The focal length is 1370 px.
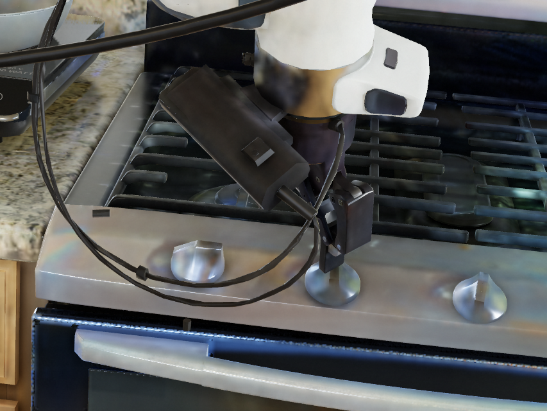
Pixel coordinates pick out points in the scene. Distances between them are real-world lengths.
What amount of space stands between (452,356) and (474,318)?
55 millimetres

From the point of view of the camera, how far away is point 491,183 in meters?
1.49

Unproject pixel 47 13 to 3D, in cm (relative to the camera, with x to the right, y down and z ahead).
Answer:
(-25.3, -21.4, 152.3)

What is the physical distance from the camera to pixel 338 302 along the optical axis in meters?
1.17

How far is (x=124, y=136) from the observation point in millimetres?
1473

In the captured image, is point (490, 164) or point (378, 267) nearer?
point (378, 267)

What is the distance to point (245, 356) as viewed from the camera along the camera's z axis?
1217 millimetres

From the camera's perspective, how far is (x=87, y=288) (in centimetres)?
118.8

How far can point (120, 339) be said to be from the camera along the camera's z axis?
3.959ft

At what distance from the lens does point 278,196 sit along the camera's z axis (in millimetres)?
971

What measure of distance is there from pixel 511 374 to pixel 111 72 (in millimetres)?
729

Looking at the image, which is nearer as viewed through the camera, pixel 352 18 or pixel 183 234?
pixel 352 18

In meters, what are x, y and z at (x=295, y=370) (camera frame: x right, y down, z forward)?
(0.020, 0.147, 1.219)

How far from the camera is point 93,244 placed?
1033 mm

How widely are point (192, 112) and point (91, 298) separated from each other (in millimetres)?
255

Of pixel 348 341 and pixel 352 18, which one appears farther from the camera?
pixel 348 341

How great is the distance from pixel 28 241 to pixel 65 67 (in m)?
0.35
